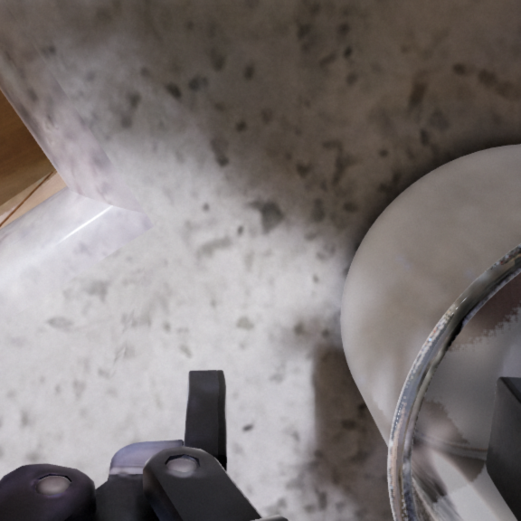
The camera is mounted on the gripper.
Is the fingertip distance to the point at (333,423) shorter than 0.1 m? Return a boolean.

true

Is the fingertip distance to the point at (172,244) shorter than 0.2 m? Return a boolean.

true

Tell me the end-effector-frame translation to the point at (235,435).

0.020 m to the left, then 0.036 m down, then 0.060 m forward

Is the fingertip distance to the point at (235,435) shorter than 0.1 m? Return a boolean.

true

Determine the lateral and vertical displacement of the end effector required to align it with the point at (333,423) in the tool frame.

0.008 m to the right, then 0.032 m down

